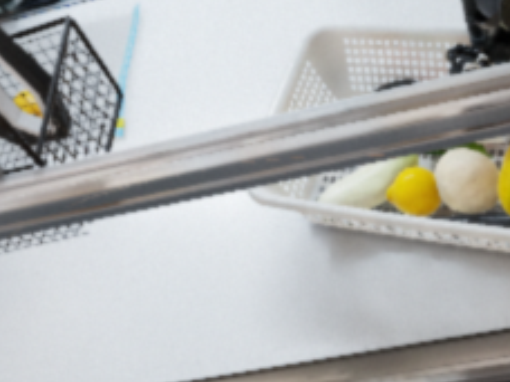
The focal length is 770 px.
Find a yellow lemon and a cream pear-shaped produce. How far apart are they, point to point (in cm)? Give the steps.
Yellow lemon: pixel (410, 188), depth ≈ 84.0 cm
Cream pear-shaped produce: pixel (459, 170), depth ≈ 81.2 cm
Difference in the image plane ≈ 5.1 cm
Depth difference = 84.0 - 81.2 = 2.8 cm
Total distance = √(difference in the image plane² + depth difference²) = √(5.1² + 2.8²) = 5.8 cm
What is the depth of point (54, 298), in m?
0.966
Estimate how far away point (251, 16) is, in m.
1.161
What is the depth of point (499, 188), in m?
0.797
